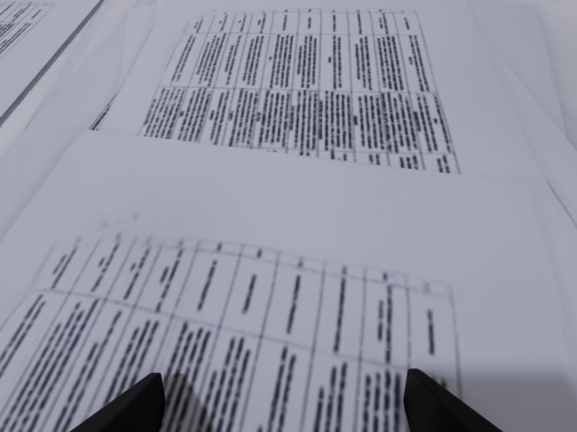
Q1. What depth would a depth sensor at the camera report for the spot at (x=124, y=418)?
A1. Looks like 69 millimeters.

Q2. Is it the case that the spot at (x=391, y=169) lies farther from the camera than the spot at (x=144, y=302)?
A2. Yes.

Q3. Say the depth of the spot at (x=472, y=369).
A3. It's roughly 93 millimeters from the lens.

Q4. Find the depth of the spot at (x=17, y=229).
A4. It's roughly 125 millimeters from the lens.

